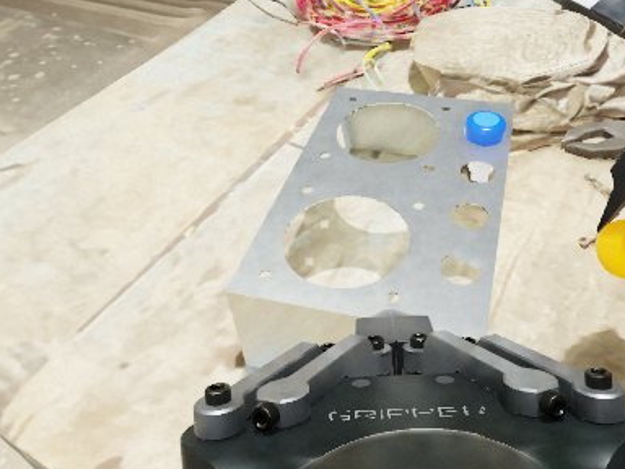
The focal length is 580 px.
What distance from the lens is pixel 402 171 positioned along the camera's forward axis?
1.185 ft

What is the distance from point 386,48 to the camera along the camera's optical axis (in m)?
0.592

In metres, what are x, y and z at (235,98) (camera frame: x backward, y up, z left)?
(-0.561, 0.132, 0.074)

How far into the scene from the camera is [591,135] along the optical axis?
1.485 ft

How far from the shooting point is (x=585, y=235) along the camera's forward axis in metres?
0.388

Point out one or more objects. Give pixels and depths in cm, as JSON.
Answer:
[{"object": "blue indicator lamp", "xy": [484, 134], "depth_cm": 36.4}]

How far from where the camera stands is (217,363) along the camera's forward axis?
1.158 feet

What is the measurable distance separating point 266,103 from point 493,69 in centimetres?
21.3

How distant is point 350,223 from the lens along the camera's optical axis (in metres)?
0.422

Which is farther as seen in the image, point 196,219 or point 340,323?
point 196,219

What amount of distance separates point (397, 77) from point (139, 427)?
0.389m

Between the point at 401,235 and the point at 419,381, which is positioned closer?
the point at 419,381

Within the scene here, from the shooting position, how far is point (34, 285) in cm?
41.5

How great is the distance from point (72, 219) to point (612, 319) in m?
0.388

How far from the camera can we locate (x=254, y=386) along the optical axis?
128mm

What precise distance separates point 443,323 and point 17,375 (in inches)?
10.02

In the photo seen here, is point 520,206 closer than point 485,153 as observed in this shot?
No

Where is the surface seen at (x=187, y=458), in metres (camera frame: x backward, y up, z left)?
(-0.118, -0.043, 0.024)
